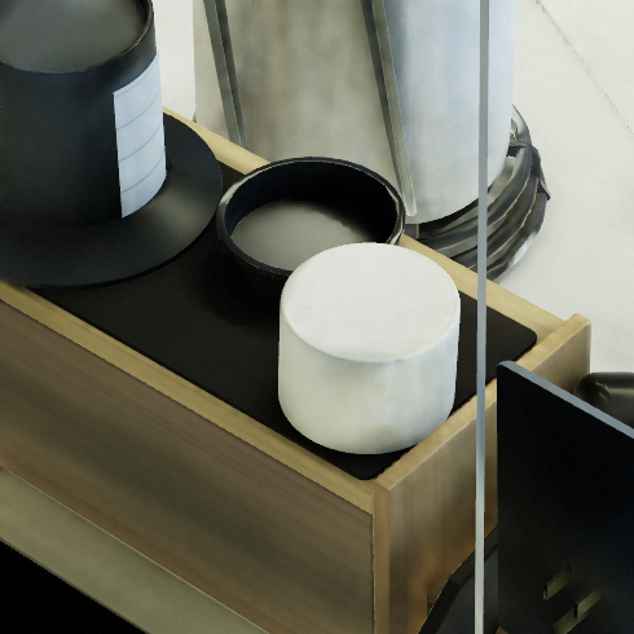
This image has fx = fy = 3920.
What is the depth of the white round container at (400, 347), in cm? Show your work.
Actual size ≈ 7.5 cm
Edge pixels: (366, 454), (371, 243)
Apparent size = √((371 − 366)² + (454 − 243)²) = 211 px
Depth = focal length × actual size / apparent size = 3920 × 7.5 / 211 = 139.3 cm
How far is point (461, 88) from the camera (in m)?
1.642
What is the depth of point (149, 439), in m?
1.409
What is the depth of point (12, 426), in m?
1.467
